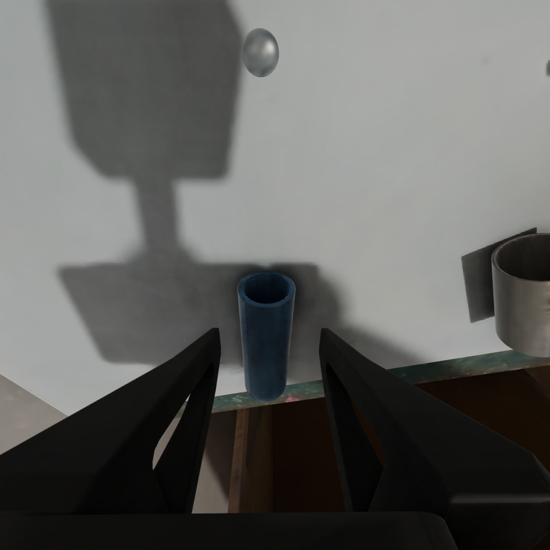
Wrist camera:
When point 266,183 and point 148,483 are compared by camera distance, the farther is point 266,183.
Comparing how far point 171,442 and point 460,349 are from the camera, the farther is point 460,349.
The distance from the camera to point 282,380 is 128 mm.
